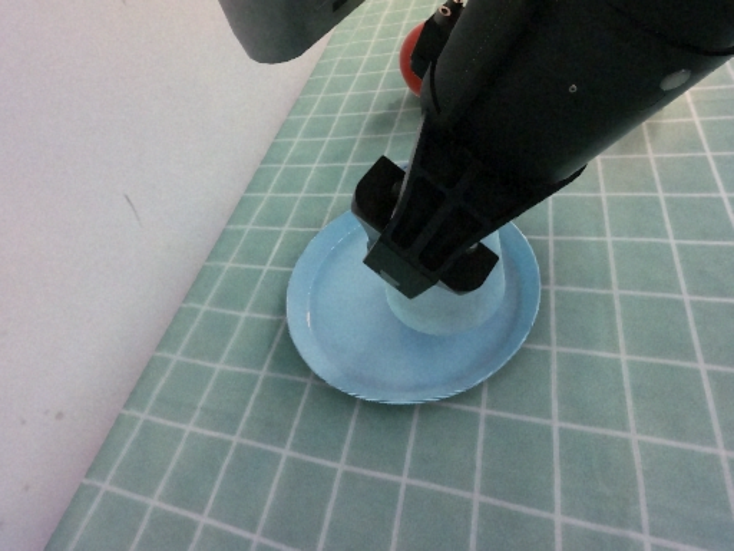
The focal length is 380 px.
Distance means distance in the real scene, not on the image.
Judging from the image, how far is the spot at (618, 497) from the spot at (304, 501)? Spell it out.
seventeen centimetres
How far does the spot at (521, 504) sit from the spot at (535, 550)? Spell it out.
two centimetres
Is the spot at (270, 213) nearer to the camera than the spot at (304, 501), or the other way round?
the spot at (304, 501)
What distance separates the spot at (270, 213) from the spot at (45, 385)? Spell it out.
twenty-two centimetres
